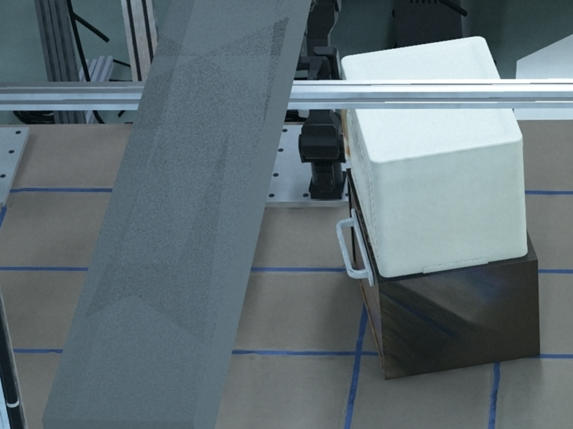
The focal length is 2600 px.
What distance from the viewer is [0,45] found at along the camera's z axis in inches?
237.07

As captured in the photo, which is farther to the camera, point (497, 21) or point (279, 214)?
point (497, 21)

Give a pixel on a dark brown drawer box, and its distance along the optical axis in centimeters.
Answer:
(504, 292), 437.1 centimeters

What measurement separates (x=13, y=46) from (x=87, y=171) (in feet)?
3.441

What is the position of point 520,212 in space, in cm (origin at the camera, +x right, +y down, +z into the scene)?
(38.5, -0.3, 429.5)

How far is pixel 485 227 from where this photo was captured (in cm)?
430.2

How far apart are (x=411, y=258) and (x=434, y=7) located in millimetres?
1411

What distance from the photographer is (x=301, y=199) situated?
4876 millimetres

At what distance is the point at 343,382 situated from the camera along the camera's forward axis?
4.453 metres

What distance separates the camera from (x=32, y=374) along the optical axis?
4547mm

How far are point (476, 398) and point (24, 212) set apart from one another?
1.040 metres

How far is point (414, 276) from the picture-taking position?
4.333 metres

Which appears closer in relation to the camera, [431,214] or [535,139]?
[431,214]

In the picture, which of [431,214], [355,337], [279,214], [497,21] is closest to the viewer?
[431,214]

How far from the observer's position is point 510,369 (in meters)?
4.440

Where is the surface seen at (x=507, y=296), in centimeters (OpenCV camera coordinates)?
(37.1, 13.8, 437.6)

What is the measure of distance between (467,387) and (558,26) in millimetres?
1656

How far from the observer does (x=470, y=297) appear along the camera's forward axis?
171.93 inches
